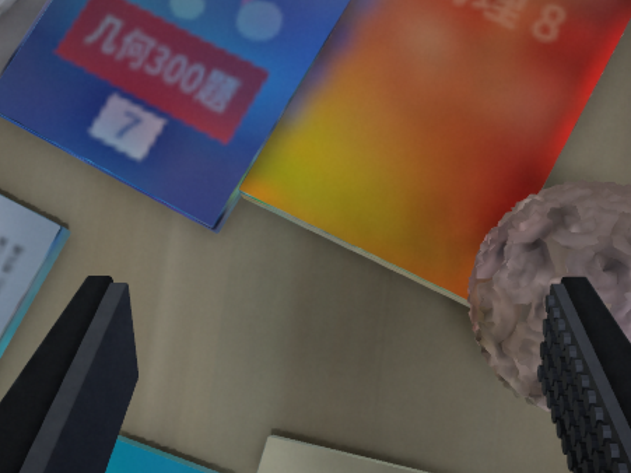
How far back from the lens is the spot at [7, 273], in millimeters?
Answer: ~565mm.
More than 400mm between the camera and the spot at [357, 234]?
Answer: Yes.
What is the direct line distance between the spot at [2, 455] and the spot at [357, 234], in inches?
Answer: ~17.5in.
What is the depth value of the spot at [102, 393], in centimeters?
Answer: ~14.4cm.
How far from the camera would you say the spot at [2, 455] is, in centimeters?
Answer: ~11.7cm.
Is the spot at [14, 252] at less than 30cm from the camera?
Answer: No.
